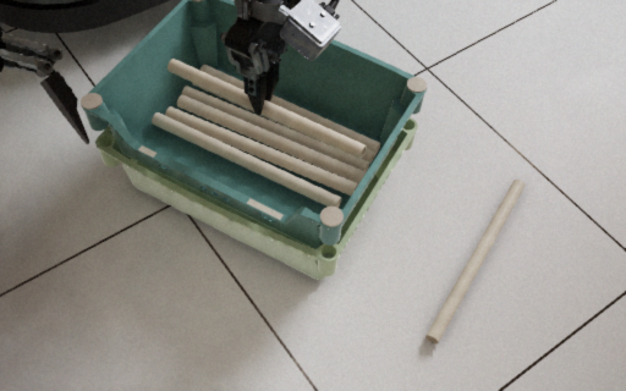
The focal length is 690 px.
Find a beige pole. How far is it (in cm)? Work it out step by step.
Pixel: (350, 143)
Edge pixels: (262, 106), (364, 152)
Size in the image = √((364 - 262)² + (152 - 106)²) = 112 px
True size ≈ 12.4 cm
Distance = focal length × true size / size in the image = 690 × 12.4 / 112 = 76.4 cm
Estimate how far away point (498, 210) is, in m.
0.85
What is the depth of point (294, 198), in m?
0.78
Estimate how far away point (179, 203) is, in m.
0.82
